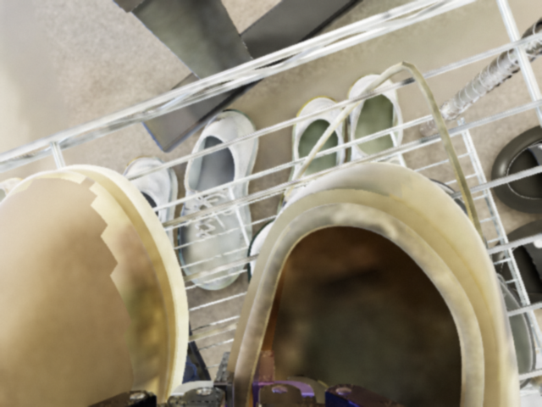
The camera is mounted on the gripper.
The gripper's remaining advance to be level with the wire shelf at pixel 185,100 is 8 centimetres.
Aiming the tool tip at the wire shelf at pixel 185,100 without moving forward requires 4 centimetres to the left and 12 centimetres up.
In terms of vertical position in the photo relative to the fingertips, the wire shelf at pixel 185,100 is further up.
